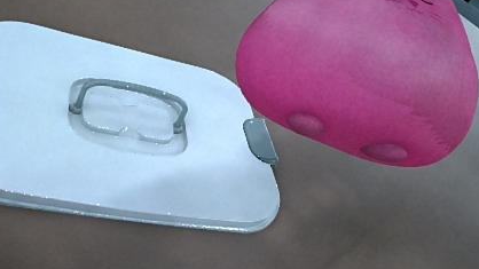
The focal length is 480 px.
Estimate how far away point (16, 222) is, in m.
0.369
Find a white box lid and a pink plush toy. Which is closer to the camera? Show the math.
White box lid: at (177, 128), depth ~ 50.9 cm
Pink plush toy: at (411, 95), depth ~ 32.0 cm
Comparison: 32.0 < 50.9
Closer to the camera: pink plush toy
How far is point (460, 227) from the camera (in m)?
0.621
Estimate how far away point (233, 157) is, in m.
0.509
